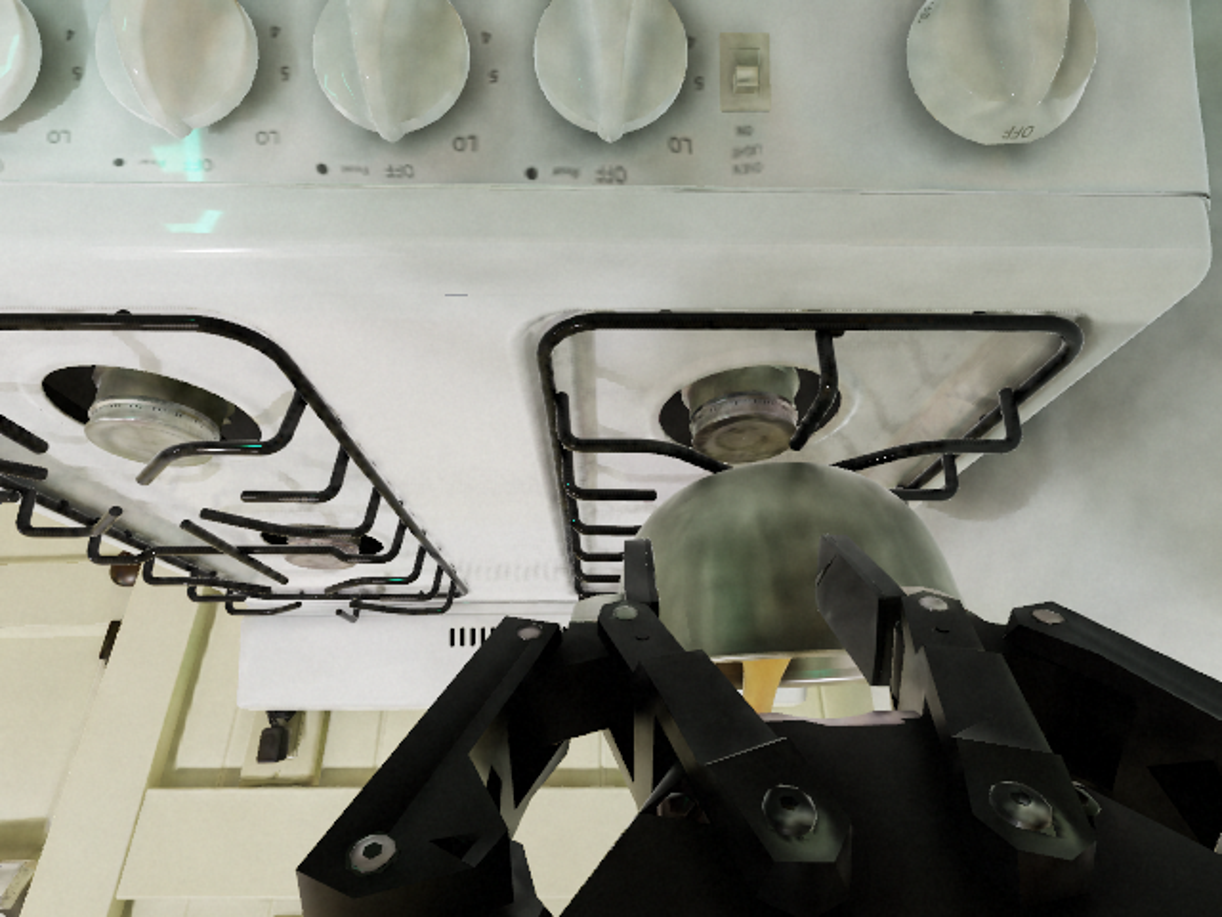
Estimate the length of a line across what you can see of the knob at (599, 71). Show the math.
Physical size ≈ 4.8 cm
Opposite edges: (537, 71), (685, 71)
Size in pixels = 685 - 537 = 148 px
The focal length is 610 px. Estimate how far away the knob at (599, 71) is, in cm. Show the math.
Distance = focal length × physical size / size in pixels = 610 × 4.8 / 148 = 19.8 cm
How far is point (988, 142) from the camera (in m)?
0.204
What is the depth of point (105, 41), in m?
0.196
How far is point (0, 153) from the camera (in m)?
0.210
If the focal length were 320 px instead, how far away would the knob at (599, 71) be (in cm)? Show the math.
Distance = focal length × physical size / size in pixels = 320 × 4.8 / 148 = 10.4 cm
